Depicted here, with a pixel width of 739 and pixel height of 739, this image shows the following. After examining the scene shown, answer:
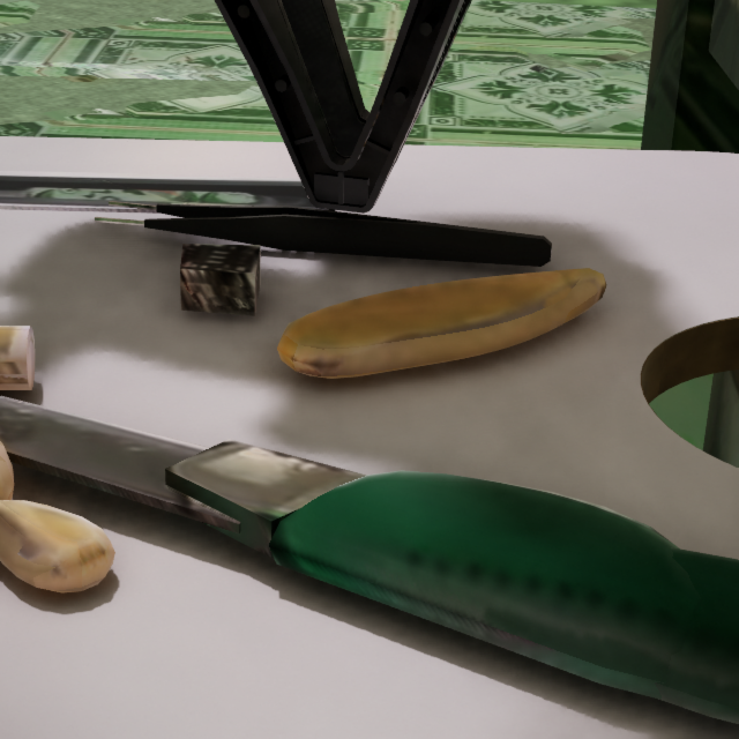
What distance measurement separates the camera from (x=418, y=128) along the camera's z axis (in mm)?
1290

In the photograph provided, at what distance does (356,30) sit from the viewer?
5.088 ft

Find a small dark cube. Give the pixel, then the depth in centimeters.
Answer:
[224,281], 34.9 centimeters

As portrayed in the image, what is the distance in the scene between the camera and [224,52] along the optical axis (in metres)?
1.468

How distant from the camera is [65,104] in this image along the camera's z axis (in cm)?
131.6

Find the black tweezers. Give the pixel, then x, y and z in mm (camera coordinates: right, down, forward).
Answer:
[330, 226], at (-9, -33, 382)

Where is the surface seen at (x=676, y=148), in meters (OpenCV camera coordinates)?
(0.129, -0.093, 0.692)

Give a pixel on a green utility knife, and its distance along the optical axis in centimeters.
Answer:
(648,625), 23.2 centimeters

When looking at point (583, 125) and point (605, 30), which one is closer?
point (583, 125)

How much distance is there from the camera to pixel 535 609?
237 millimetres

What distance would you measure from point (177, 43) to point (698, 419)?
0.865 metres

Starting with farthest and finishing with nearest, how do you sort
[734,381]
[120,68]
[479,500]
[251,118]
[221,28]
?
[221,28] → [120,68] → [251,118] → [734,381] → [479,500]

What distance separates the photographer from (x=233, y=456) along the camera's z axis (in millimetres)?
277

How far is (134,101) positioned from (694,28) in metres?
0.739

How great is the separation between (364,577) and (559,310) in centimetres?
11.2

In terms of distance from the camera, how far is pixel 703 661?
228mm

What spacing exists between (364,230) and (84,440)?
116 millimetres

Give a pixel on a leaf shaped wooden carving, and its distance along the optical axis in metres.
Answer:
(318, 336), 0.322 metres

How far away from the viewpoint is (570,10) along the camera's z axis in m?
1.646

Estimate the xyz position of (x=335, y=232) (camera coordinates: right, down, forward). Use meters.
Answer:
(-0.008, -0.032, 0.383)

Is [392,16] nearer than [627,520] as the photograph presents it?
No
